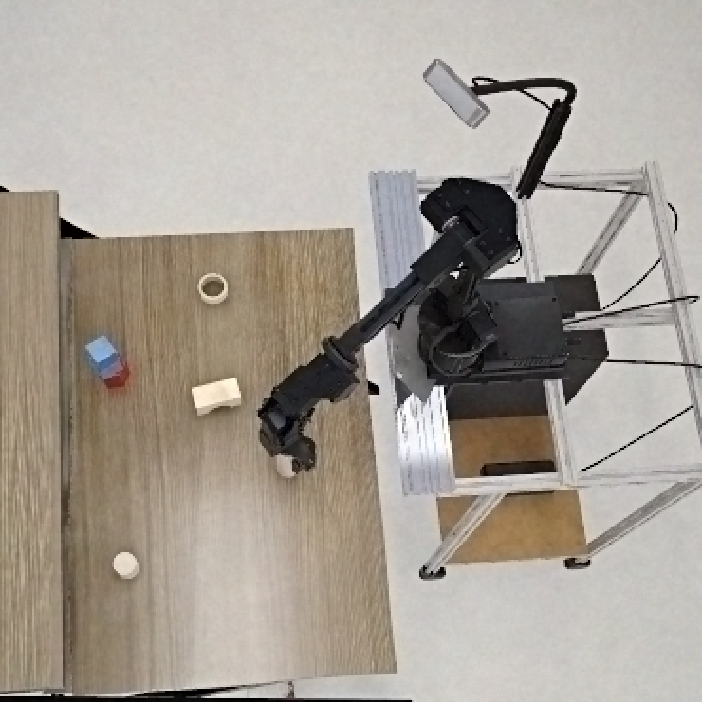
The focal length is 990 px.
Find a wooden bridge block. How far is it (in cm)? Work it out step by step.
Location: (205, 395)
Opposite edges: (193, 402), (238, 390)
Apparent size = √((238 - 193)² + (402 - 390)²) = 47 px
True size ≈ 6.2 cm
Depth = focal length · true size / apparent size = 990 · 6.2 / 47 = 130.6 cm
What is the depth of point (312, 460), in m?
1.188
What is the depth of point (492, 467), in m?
1.892
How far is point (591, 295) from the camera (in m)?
1.730
